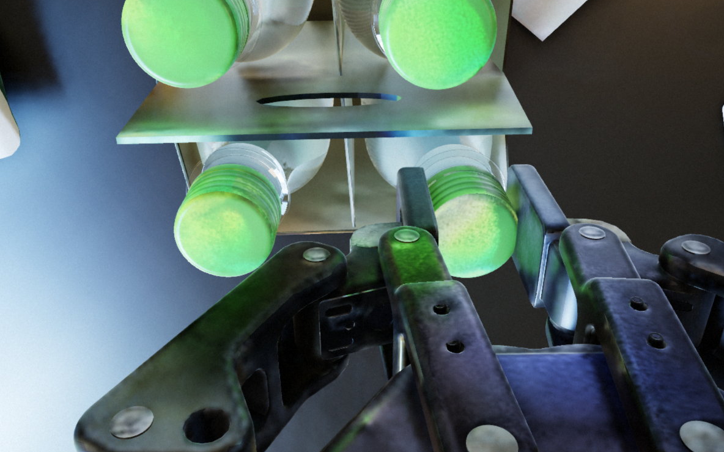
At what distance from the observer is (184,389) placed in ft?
0.291

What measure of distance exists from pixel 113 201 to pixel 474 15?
0.258m

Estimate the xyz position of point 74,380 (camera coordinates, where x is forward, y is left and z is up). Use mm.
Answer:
(394, 180, -97)

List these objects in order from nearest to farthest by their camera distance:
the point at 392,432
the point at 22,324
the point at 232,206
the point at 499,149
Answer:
the point at 392,432, the point at 232,206, the point at 499,149, the point at 22,324

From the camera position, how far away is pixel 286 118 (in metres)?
0.154

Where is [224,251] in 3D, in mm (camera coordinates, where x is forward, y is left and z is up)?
(160, 35, -7)

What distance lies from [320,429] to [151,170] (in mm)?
205

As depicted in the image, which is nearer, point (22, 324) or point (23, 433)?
point (22, 324)

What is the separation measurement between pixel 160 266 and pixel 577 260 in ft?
0.934

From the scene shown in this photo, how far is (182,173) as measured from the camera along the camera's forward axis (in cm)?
32.8

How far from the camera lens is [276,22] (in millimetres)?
189

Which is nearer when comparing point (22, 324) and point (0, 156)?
point (0, 156)

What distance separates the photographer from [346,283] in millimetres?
121

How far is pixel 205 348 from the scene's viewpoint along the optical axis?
97 mm

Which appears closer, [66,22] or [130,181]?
[66,22]

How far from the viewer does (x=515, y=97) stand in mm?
167

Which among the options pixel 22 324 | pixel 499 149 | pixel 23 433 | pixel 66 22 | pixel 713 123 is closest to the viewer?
pixel 499 149

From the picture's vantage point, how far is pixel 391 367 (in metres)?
0.125

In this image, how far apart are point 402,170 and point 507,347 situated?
0.071m

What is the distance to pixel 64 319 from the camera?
0.372 metres

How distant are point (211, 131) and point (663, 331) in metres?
0.104

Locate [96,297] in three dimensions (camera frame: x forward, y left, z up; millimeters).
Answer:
(365, 154, -41)

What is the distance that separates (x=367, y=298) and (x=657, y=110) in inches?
10.07
